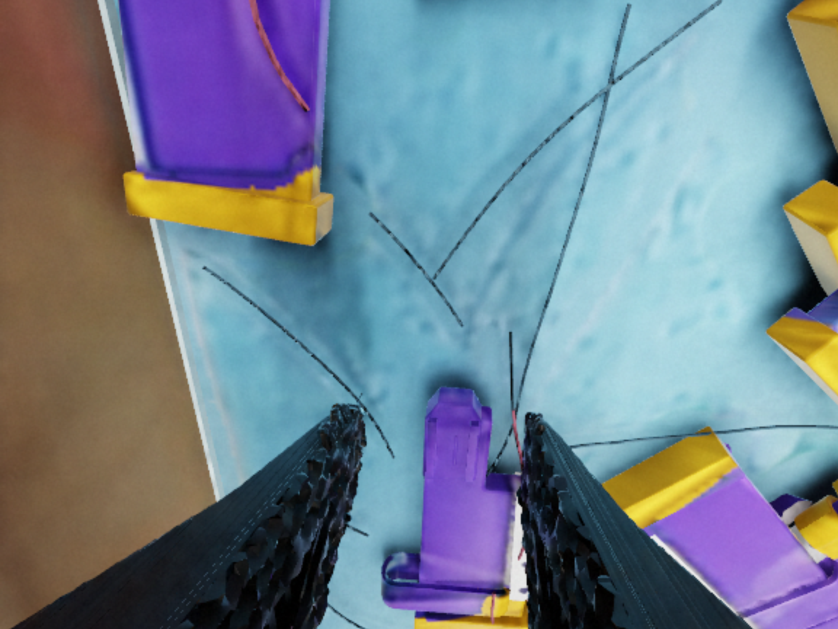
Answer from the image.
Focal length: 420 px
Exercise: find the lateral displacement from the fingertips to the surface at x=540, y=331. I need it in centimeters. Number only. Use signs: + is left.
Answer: -2.2
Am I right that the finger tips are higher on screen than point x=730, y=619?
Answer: yes
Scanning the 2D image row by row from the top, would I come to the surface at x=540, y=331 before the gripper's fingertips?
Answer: yes
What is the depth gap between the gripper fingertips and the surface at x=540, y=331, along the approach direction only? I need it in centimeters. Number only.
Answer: 1.5
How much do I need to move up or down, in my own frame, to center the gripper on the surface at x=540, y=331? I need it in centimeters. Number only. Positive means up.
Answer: 1.7
